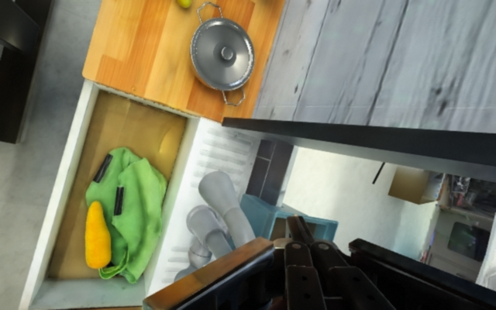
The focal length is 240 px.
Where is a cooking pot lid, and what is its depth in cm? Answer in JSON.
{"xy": [218, 36], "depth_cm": 34.0}
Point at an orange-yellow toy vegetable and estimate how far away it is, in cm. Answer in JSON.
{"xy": [98, 256], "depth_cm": 37.8}
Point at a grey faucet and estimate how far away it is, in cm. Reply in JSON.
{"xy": [218, 184], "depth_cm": 24.4}
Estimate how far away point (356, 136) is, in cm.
17.7
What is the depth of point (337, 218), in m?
1.378
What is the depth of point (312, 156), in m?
1.231
